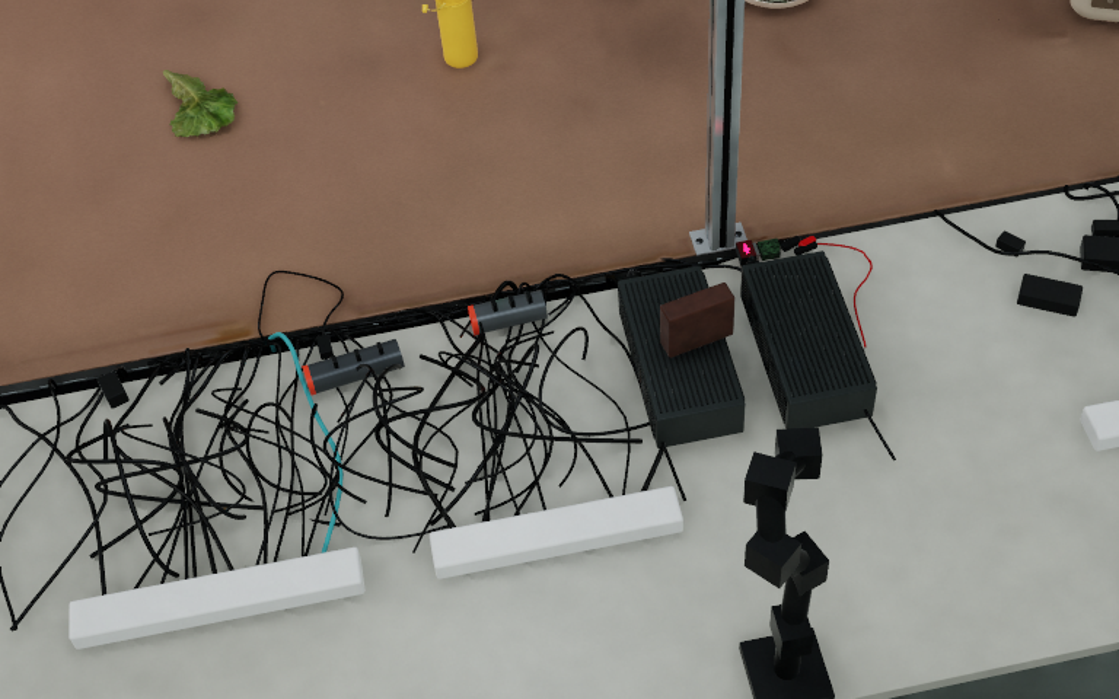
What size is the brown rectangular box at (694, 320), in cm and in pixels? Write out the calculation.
Actual size ~ 11.4 cm
Edge pixels: (660, 333), (734, 306)
Apparent size = sqrt((734 - 660)**2 + (333 - 306)**2) = 79 px
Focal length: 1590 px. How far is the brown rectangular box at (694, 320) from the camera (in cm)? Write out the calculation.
Depth = focal length * actual size / apparent size = 1590 * 11.4 / 79 = 229.4 cm
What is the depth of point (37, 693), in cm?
213.1
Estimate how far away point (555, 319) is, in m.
2.471
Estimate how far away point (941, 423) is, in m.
2.311
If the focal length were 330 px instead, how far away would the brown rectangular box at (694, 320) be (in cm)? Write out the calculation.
Depth = focal length * actual size / apparent size = 330 * 11.4 / 79 = 47.6 cm
